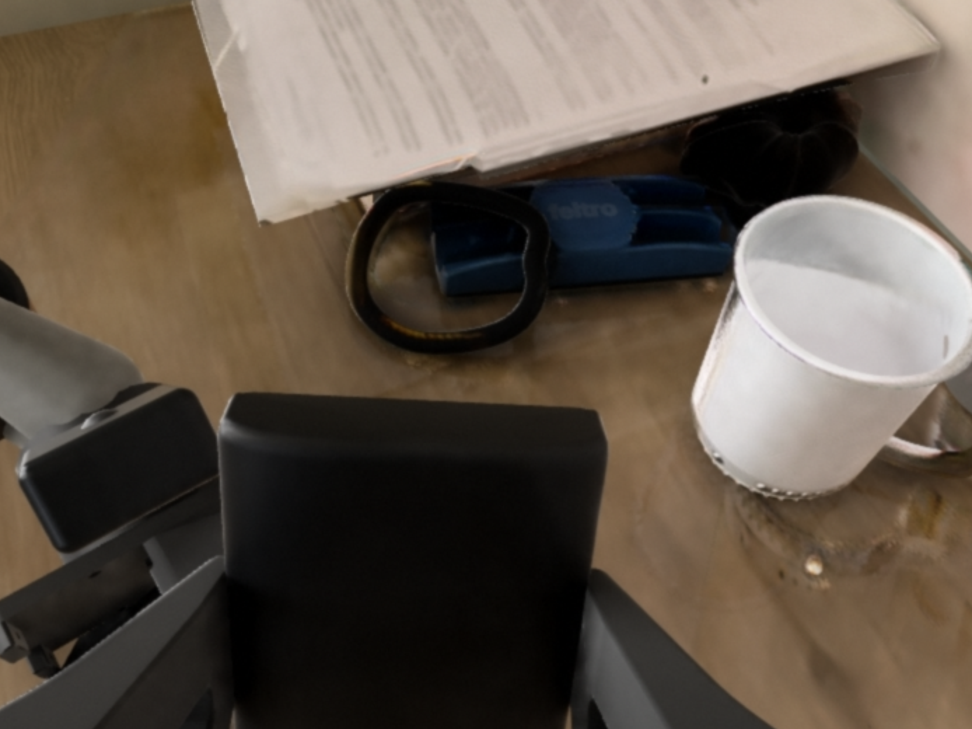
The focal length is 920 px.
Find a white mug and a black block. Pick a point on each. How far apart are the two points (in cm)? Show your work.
White mug: at (804, 318), depth ≈ 38.9 cm
Black block: at (384, 669), depth ≈ 10.2 cm
Gap across the image ≈ 15.7 cm
Depth gap = 38.9 − 10.2 = 28.7 cm
Total distance = √(gap across the image² + depth gap²) = √(15.7² + 28.7²) = 32.7 cm
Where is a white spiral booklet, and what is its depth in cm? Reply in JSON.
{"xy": [363, 67], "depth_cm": 39.0}
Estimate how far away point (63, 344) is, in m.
0.29
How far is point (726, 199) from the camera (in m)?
0.48
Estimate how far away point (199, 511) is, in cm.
27.6
